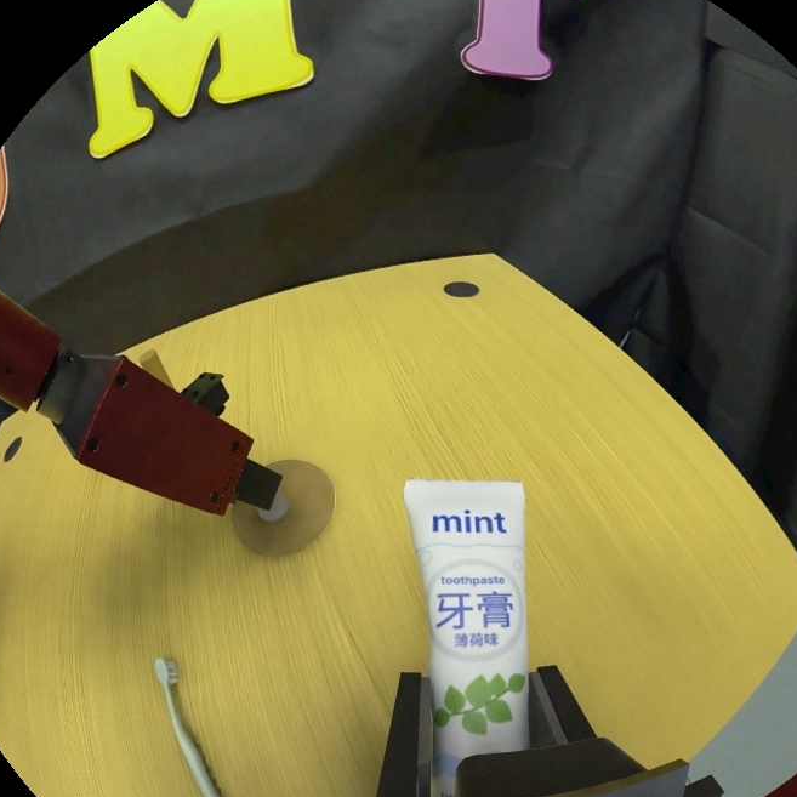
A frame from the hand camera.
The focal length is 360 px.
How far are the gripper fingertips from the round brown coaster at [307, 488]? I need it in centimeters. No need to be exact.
25 cm
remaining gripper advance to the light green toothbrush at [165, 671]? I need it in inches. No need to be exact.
3 in
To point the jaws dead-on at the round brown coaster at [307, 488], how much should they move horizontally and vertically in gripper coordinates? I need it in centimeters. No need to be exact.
left: 13 cm, then up: 4 cm
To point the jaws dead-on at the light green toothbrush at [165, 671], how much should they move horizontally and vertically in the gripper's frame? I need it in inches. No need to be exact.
left: 9 in, then down: 3 in
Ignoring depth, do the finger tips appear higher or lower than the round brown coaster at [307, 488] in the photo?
lower
